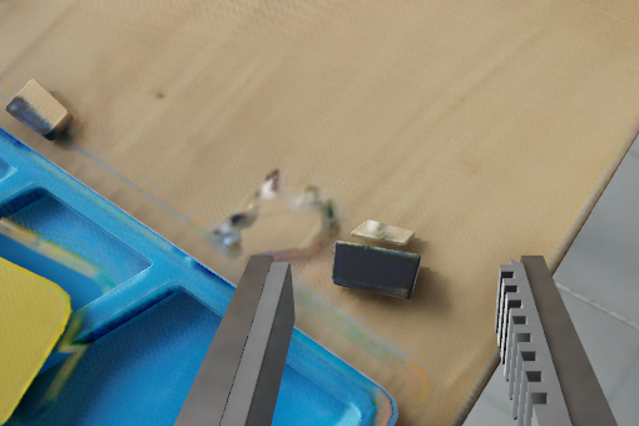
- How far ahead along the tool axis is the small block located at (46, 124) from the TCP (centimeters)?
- Approx. 4 centimeters
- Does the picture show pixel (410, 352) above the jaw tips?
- No
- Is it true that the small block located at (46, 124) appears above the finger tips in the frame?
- Yes
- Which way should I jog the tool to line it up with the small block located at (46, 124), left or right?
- Left
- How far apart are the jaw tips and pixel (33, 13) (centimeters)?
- Approx. 11 centimeters
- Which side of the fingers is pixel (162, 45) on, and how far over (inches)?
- Left 2 inches
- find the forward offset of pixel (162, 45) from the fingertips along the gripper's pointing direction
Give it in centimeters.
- Approx. 6 centimeters
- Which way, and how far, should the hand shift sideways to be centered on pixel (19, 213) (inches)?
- Left 3 inches
